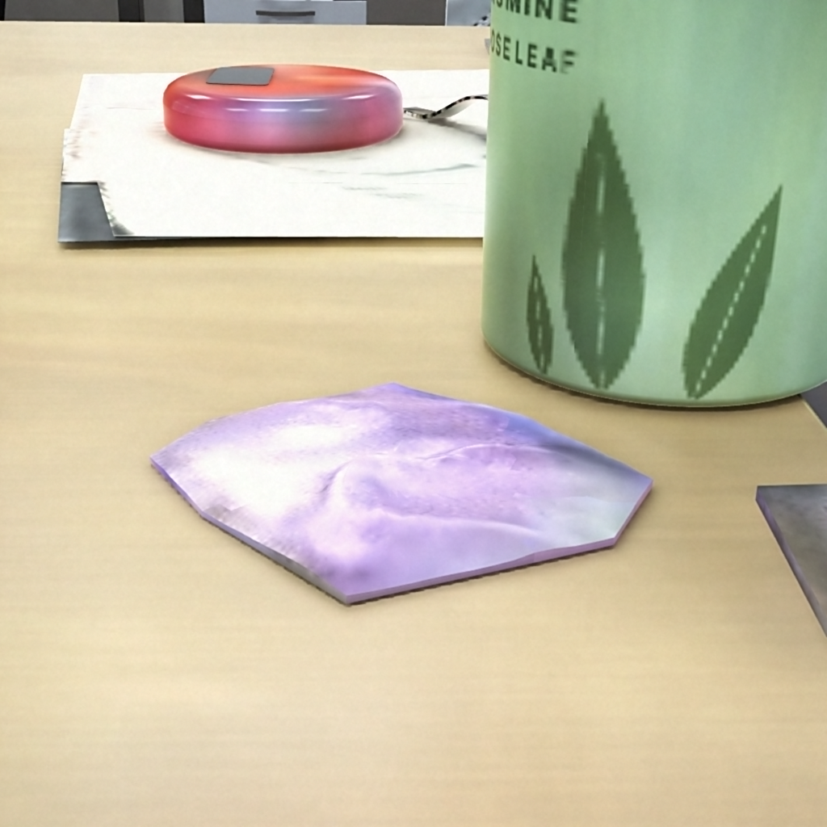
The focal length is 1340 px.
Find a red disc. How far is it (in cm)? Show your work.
Pixel: (358, 115)
Opposite edges: (163, 109), (403, 109)
Apparent size = 403 - 163 = 240 px
Actual size: about 8.9 cm
Distance = focal length * actual size / apparent size = 1340 * 8.9 / 240 = 49.7 cm
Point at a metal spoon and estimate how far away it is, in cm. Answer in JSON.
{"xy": [430, 114], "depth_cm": 53.4}
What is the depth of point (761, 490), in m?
0.245
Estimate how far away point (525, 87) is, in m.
0.277
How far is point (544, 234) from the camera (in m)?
0.283
